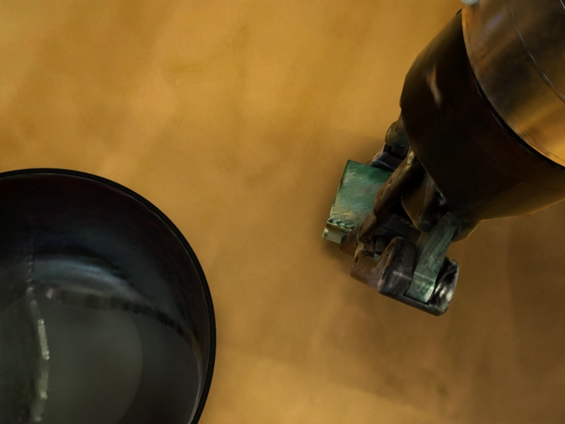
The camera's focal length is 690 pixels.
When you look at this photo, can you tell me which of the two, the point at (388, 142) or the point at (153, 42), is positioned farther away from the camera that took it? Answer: the point at (153, 42)
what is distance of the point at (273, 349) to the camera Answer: ~14.4 in
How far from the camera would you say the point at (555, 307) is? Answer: ~14.9 in
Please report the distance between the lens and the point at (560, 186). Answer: ~8.4 in
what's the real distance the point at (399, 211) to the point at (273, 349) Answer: ~4.5 in
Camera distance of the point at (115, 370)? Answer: ~14.0 in
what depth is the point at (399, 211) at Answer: ~11.8 in
